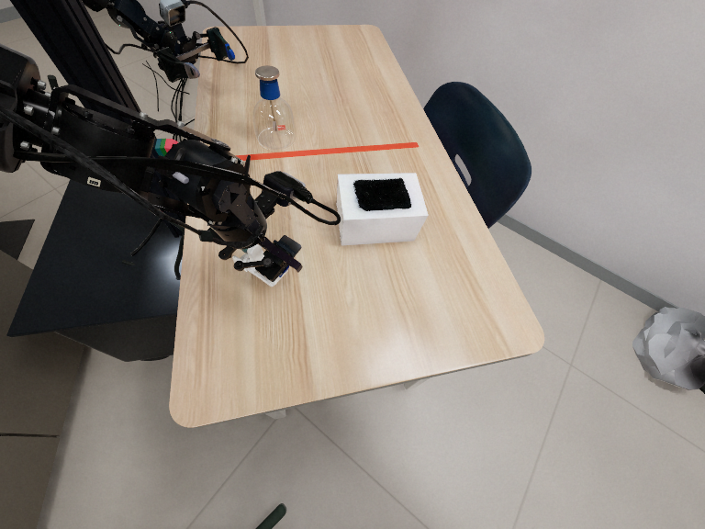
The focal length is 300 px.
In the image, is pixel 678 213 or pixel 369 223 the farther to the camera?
pixel 678 213

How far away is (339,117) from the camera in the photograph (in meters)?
0.795

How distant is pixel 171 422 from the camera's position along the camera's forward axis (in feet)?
3.380

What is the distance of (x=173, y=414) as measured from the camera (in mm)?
418

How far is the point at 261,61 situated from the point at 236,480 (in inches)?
51.52

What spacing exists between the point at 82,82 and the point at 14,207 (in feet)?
4.990

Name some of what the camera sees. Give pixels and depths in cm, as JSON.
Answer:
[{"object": "white box", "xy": [382, 225], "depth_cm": 54.2}, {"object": "blue stopper", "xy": [268, 83], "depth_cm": 59.9}, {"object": "clear flask", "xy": [278, 115], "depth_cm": 64.1}]

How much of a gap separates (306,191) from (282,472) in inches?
38.77

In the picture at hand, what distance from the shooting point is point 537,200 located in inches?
55.03

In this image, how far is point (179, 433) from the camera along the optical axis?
1.016 metres

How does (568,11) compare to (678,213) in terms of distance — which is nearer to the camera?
(568,11)

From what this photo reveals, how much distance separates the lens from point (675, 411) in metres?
1.163

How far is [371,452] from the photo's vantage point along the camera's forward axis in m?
1.026

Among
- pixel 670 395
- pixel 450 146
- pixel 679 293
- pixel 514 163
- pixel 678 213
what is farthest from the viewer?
pixel 679 293

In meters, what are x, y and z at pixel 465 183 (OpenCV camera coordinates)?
(0.302, -0.217, 0.804)

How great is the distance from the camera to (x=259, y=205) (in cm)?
38.1

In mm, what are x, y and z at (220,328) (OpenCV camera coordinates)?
(-212, 103, 485)

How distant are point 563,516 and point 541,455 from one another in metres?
0.169
